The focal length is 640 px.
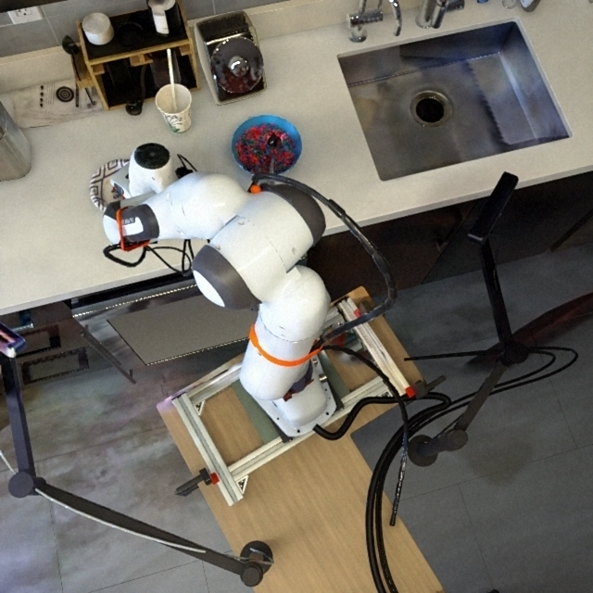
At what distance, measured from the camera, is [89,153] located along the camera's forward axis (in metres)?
1.635

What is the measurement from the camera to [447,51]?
1890 millimetres

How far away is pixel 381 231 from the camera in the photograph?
1.735 m

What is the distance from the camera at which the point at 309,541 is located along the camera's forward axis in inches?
58.58

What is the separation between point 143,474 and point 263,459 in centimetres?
88.5

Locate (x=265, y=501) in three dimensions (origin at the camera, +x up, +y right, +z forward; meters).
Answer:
(-0.482, -0.073, 1.512)

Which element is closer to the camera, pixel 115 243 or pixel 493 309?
pixel 115 243

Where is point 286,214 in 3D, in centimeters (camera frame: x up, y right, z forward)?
(11.8, -1.4, 92.5)

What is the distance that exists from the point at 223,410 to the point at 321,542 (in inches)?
15.10

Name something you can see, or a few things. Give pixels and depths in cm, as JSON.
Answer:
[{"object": "patterned paper cup", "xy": [184, 123], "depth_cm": 161.4}, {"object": "flat printed paper", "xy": [26, 102], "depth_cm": 167.2}, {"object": "blue bowl", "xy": [245, 126], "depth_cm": 161.4}]

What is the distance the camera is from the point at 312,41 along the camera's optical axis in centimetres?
176.5

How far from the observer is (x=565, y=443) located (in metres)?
2.314

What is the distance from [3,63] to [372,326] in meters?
1.131

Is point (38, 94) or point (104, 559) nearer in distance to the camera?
point (38, 94)

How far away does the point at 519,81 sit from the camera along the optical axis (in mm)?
1899

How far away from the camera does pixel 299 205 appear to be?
3.054ft

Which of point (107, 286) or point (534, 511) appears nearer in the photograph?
point (107, 286)

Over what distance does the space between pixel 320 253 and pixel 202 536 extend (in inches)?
42.63
